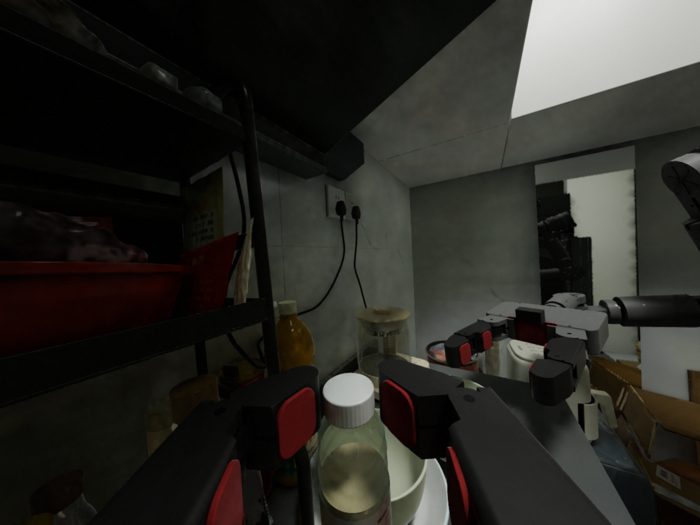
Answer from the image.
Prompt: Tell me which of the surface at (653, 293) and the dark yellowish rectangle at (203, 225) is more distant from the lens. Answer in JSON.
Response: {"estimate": "surface at (653, 293)"}

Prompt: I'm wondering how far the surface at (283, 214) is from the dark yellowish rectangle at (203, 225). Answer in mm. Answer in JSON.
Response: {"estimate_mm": 224}

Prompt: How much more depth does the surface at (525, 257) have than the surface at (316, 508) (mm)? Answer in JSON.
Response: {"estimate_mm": 715}

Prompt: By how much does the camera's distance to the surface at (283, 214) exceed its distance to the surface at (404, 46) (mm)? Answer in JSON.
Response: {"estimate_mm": 125}

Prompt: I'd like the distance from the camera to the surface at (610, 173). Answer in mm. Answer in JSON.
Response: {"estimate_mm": 852}

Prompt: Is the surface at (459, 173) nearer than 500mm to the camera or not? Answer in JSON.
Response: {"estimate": false}

